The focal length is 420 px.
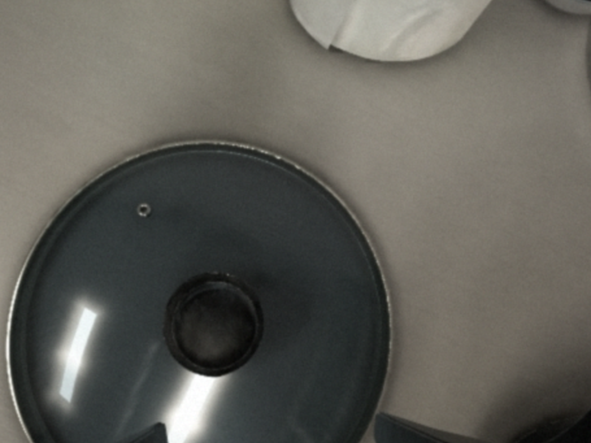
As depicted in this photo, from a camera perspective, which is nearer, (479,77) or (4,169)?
(4,169)

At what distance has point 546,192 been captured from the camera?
14.22 inches

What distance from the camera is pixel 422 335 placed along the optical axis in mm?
315

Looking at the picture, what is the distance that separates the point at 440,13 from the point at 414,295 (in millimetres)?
194

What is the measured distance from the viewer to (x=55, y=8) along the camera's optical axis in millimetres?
291

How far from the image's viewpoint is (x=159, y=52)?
305 millimetres

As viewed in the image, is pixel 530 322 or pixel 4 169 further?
pixel 530 322

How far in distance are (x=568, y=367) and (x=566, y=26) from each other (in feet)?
0.959

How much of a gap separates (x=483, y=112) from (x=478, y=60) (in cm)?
4.8

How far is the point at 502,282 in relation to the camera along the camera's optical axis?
13.28 inches

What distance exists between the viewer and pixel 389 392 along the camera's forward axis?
302 millimetres

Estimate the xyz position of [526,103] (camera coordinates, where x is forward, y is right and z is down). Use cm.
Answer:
(37.3, 19.3, -10.1)

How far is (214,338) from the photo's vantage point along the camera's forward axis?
222 millimetres

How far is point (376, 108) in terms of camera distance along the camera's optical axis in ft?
1.113

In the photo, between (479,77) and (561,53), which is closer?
(479,77)

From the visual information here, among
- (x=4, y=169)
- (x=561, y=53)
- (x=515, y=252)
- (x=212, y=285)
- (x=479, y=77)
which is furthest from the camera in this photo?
(x=561, y=53)

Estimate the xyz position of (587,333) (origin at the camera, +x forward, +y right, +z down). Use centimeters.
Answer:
(34.7, 21.8, 8.3)

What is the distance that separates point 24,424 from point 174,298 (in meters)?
0.113

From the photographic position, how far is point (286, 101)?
1.057ft

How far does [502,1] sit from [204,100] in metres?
0.284

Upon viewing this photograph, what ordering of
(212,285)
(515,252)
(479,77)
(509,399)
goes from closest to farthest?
1. (212,285)
2. (509,399)
3. (515,252)
4. (479,77)

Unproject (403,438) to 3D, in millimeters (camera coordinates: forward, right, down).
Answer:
(127, 30, 62)

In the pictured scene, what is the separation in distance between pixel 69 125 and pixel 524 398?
37.8cm
